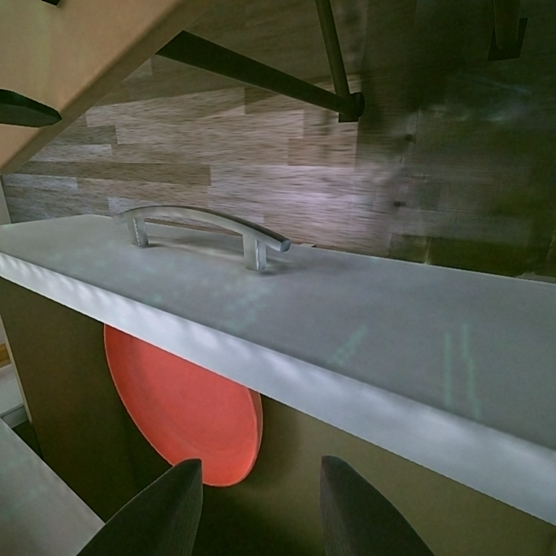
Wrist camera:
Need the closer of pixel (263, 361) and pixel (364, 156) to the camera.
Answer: pixel (263, 361)
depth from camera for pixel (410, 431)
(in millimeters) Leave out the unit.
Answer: 83
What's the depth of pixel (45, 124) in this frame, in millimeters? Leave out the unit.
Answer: 236
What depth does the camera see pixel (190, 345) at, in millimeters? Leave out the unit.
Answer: 125
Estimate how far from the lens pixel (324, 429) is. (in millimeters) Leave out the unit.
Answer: 244
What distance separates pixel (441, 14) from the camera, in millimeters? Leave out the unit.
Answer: 704
